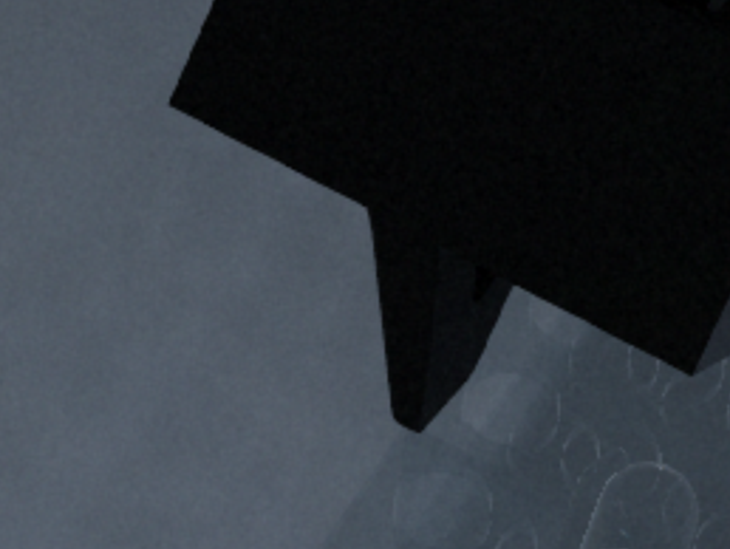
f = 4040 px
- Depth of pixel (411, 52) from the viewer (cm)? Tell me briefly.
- About 28 centimeters.
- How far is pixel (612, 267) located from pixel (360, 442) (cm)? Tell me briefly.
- Around 30 centimeters.
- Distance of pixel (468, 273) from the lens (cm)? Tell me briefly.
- I'd estimate 40 centimeters.
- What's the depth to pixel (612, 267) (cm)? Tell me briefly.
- Roughly 28 centimeters.
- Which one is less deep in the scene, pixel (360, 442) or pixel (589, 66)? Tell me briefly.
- Looks like pixel (589, 66).
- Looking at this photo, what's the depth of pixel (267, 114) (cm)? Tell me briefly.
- 28 centimeters from the camera.
